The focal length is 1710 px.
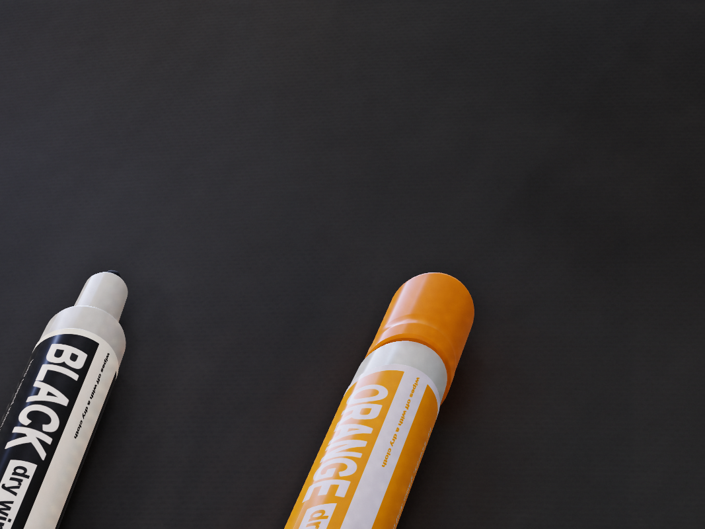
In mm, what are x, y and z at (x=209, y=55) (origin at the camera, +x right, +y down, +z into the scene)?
(-39, -57, 469)

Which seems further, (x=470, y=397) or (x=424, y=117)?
(x=424, y=117)

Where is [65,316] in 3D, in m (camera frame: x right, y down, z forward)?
(-0.059, 0.011, 0.354)

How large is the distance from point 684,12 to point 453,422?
167mm

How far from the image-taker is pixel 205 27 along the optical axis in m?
0.480

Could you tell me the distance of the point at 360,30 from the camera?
0.468 m

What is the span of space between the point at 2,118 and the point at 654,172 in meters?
0.176

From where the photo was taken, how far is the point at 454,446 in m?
0.336

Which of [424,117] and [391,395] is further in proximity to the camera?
[424,117]

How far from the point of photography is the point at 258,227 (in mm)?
406

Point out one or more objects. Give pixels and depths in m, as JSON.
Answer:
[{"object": "orange marker", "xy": [396, 432], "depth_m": 0.311}]

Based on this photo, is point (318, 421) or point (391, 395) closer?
point (391, 395)

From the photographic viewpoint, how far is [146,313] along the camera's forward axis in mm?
385

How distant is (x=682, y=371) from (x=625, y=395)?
0.014 m

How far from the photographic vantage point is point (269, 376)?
36.1cm

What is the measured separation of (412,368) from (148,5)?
0.669 ft

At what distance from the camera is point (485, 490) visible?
0.324 metres

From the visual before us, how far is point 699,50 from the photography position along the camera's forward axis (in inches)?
17.44
